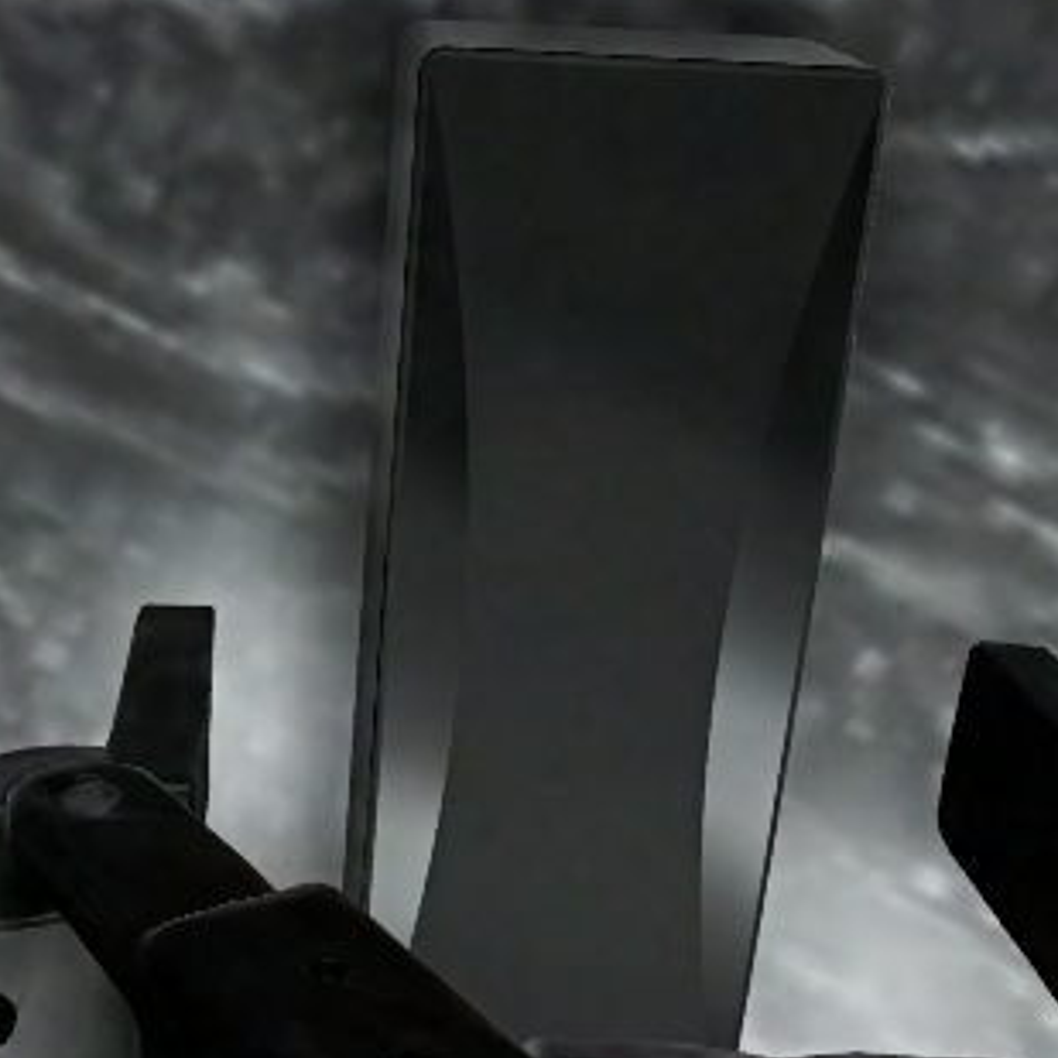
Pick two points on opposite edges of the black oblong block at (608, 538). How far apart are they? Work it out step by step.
Physical size ≈ 4.5 cm
Endpoints: (366, 522), (821, 553)
Size in the image = sqrt((821 - 366)^2 + (553 - 522)^2) = 456 px
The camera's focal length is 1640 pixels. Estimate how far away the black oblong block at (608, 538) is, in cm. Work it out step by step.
Distance from the camera = focal length * physical size / size in the image = 1640 * 4.5 / 456 = 16.2 cm
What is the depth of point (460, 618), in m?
0.165
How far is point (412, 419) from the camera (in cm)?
15.8
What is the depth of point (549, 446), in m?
0.160
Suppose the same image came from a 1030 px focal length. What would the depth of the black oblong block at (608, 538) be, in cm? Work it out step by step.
Distance from the camera = focal length * physical size / size in the image = 1030 * 4.5 / 456 = 10.2 cm
